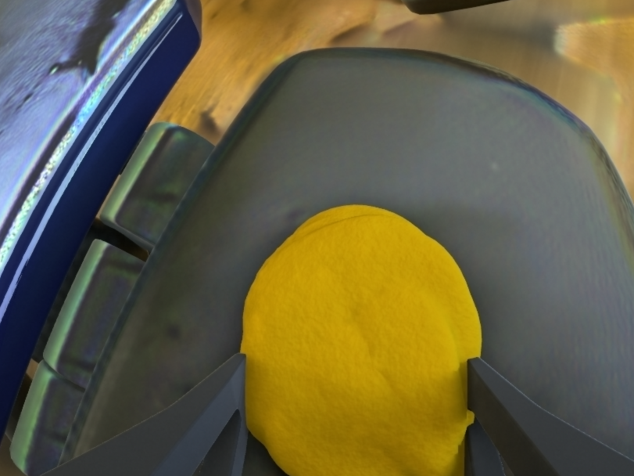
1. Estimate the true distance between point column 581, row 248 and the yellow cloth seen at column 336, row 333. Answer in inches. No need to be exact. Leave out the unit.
3
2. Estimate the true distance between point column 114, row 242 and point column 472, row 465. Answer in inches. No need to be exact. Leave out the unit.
7
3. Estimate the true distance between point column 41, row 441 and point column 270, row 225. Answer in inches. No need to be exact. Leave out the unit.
6
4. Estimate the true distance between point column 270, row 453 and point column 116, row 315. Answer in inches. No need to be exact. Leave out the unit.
4
